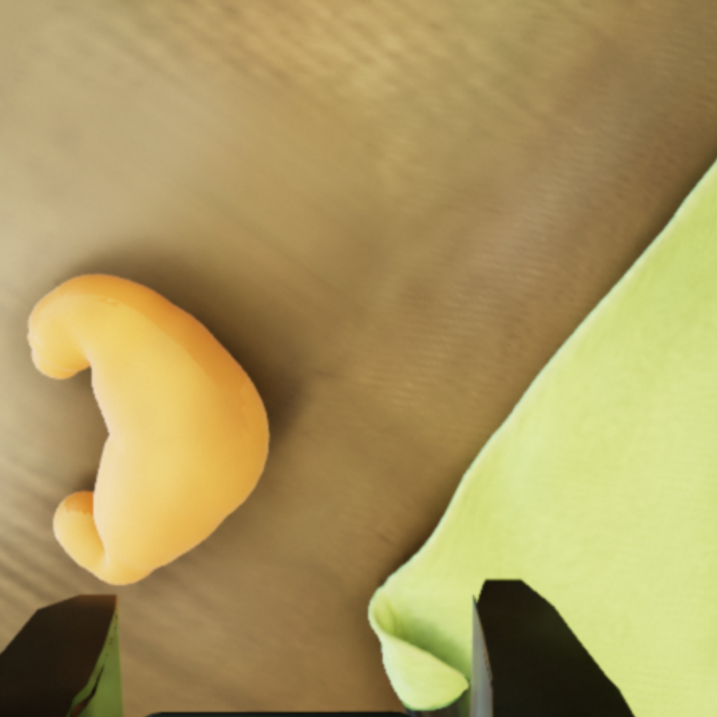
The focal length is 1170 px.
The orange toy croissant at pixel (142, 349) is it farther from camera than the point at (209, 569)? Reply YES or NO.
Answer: NO
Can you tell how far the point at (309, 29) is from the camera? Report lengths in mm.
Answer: 216 millimetres
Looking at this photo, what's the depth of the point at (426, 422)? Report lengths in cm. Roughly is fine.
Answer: 25 centimetres
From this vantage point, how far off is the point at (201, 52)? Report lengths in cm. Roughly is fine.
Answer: 22 centimetres
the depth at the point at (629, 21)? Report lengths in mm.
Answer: 216 millimetres
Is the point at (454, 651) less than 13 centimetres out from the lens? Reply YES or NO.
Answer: NO
